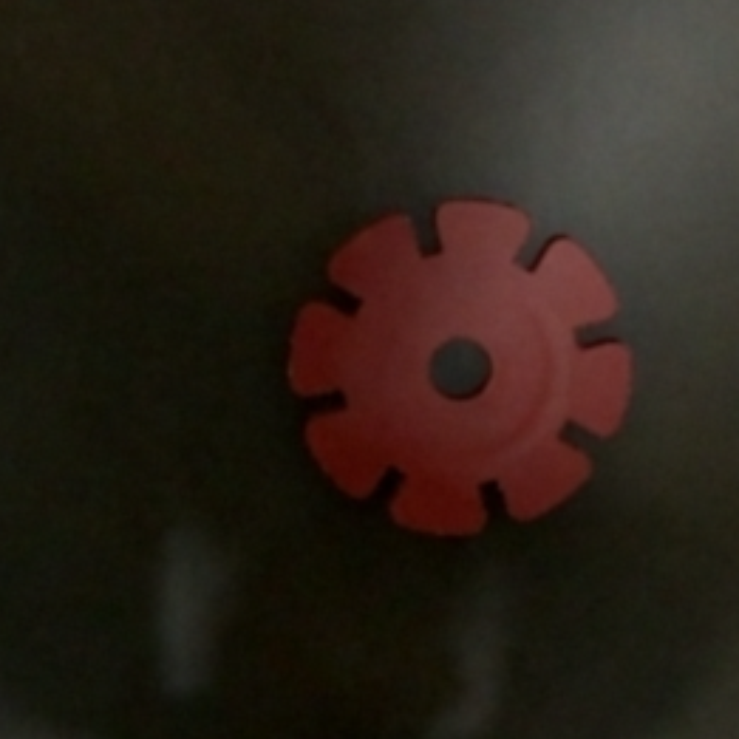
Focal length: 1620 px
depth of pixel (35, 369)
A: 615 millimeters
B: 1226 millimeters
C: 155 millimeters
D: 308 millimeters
C

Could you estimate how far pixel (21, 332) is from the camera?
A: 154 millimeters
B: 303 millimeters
A

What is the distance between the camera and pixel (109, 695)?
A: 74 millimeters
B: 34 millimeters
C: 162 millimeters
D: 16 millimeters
C

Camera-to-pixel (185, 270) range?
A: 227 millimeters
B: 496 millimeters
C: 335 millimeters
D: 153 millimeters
D

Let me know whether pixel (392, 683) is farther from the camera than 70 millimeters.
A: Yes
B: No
A

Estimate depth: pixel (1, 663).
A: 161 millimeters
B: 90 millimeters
A

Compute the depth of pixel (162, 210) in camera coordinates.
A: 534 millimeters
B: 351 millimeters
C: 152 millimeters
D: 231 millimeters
C

